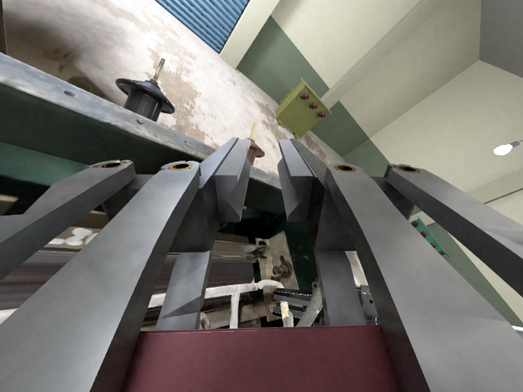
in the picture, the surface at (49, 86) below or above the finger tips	Above
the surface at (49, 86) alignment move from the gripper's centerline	0.24 m to the left, 0.05 m up
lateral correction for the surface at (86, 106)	Left
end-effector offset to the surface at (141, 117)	0.18 m to the left, 0.01 m up, 0.17 m forward
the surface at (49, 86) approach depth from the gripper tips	0.12 m
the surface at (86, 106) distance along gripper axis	0.12 m
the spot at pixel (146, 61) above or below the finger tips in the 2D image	Above
